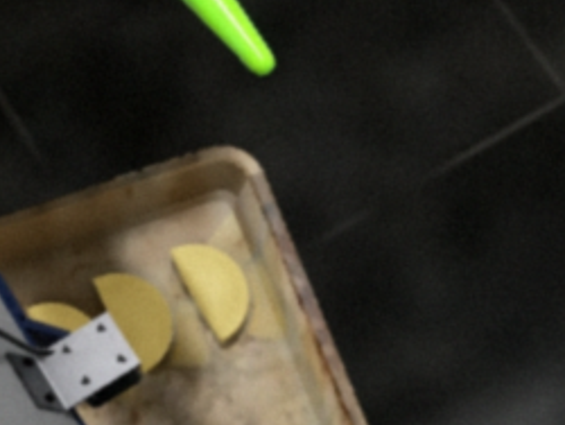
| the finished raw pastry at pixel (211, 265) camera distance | 1.03 m. |
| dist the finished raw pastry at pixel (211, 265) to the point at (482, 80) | 0.60 m. |
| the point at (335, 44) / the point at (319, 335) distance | 0.62 m. |
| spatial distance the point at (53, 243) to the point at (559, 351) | 0.56 m. |
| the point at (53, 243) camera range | 1.04 m. |
